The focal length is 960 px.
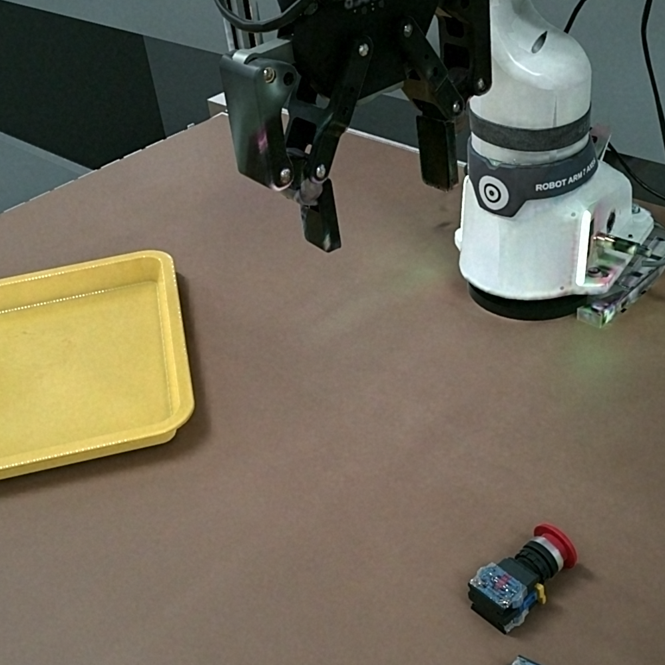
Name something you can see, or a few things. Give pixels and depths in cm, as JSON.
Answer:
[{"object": "yellow tray", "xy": [98, 321], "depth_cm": 105.6}, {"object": "button", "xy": [494, 601], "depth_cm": 65.9}]

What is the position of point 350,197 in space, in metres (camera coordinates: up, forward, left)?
(0.173, 1.236, -0.023)

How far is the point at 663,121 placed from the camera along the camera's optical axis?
3.226 feet

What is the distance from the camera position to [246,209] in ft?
4.072

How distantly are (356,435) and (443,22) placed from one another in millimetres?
452

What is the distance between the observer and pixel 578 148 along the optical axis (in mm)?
888

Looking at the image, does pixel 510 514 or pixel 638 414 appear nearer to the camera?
pixel 510 514

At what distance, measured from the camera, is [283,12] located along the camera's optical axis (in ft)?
1.345

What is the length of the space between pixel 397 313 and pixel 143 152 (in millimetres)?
598

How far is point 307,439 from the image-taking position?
86.2 centimetres

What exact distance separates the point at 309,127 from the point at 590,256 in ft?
1.867

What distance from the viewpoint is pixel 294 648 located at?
26.83 inches

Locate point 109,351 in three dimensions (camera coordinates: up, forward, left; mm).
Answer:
(-20, 1006, 232)

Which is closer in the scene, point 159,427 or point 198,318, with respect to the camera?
point 159,427

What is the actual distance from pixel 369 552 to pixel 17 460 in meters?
0.318

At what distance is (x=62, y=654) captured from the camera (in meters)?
0.701

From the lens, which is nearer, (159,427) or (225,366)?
(159,427)

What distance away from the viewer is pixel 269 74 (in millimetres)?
402
